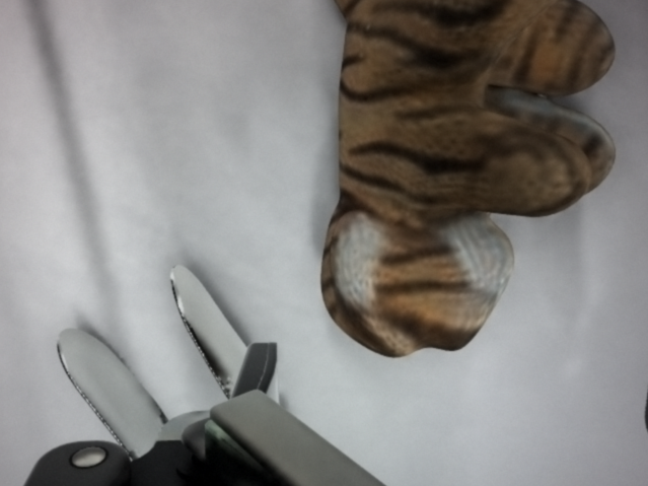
How far is pixel (523,277) from me, looking through this camera in centimeters? Round it. Number only. 27
Say the depth of pixel (199,14). In centimeters, please. Round it. Number only. 25
How far away from the viewer does pixel (290,113) sit in centimeters? Round it. Number only. 26
What's the distance from my viewpoint to pixel (589,402) in centimeters? Round it. Number only. 28
